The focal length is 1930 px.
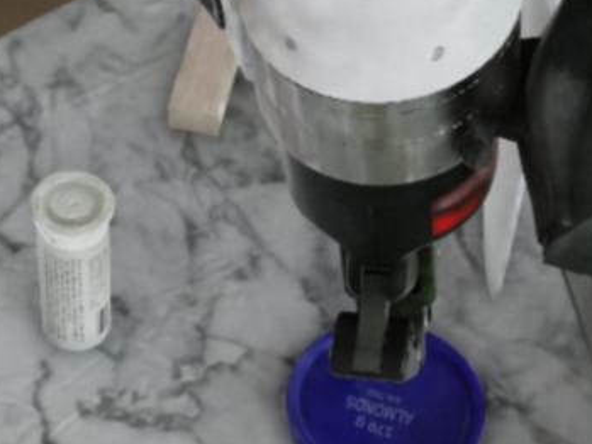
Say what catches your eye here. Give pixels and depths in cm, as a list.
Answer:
- white cylindrical container [68,300]: 81.7 cm

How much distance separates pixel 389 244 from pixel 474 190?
0.035 metres

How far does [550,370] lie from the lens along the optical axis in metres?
0.857

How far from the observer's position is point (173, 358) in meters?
0.847

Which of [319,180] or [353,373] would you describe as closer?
[319,180]

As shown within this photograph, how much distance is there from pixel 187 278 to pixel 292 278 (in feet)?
0.157

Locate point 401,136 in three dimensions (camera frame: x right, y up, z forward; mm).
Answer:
(32, 26, 592)

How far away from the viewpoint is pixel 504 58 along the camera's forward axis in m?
0.594

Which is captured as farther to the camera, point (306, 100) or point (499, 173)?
point (499, 173)

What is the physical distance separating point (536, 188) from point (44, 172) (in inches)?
13.83

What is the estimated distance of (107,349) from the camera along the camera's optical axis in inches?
33.38

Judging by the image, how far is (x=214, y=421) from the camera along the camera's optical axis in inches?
32.60

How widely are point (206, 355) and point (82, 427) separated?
0.065 m

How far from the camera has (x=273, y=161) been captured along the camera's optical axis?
3.029ft

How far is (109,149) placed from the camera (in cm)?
92.1

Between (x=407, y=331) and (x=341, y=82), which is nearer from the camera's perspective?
(x=341, y=82)

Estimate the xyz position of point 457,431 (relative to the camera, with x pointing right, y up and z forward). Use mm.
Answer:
(69, -90, 828)

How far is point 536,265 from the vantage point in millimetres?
894
